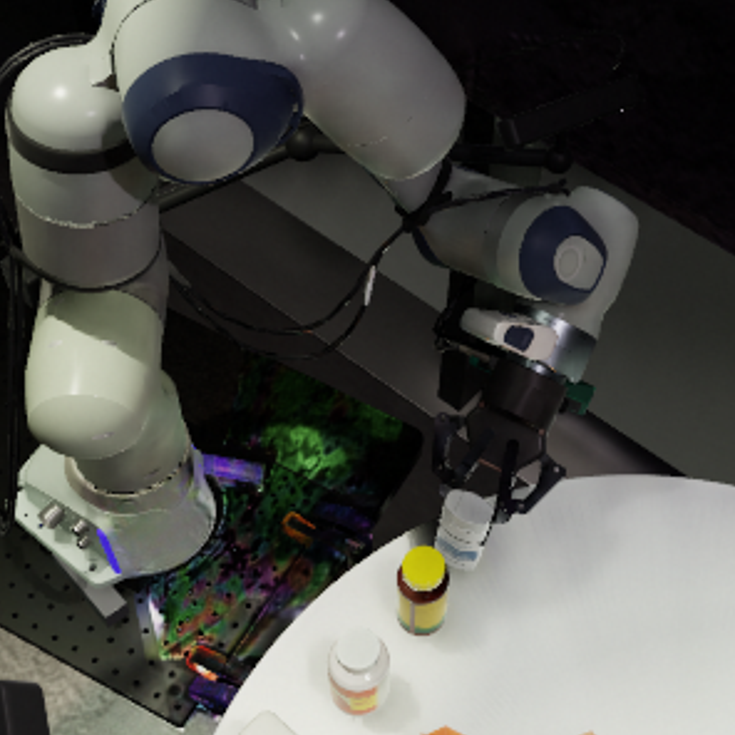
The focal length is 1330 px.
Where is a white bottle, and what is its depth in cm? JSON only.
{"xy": [366, 698], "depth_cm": 121.4}
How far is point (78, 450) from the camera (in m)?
1.115
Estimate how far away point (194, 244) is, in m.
2.936
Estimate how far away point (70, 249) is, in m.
1.035
